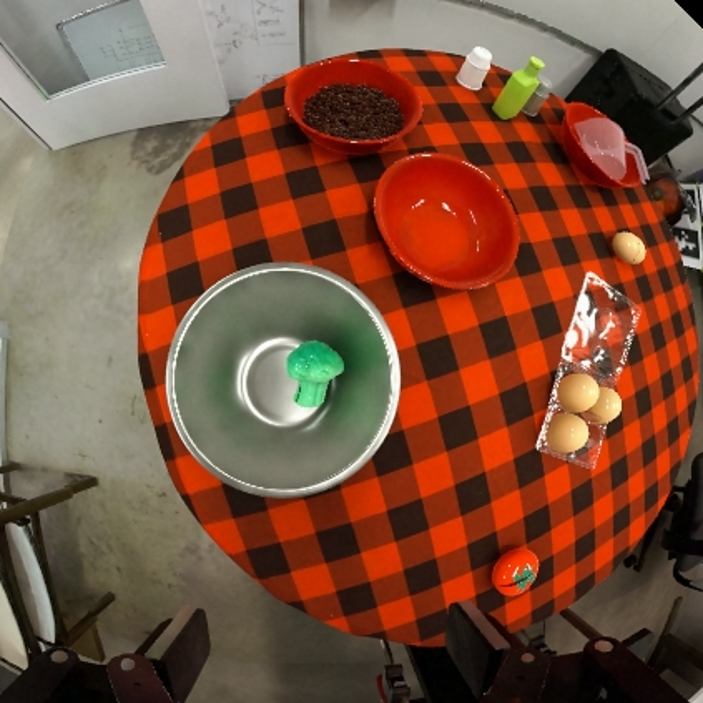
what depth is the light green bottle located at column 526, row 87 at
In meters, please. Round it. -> That's 0.35 m.
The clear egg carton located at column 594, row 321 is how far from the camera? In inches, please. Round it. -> Around 15 in.
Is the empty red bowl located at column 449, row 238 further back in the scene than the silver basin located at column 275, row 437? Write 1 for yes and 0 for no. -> 1
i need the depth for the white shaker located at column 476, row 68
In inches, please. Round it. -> I'd estimate 15 in.
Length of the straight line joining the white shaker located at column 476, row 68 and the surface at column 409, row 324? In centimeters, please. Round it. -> About 42 cm, straight-line.
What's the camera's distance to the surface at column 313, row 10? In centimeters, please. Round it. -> Close to 83 cm.
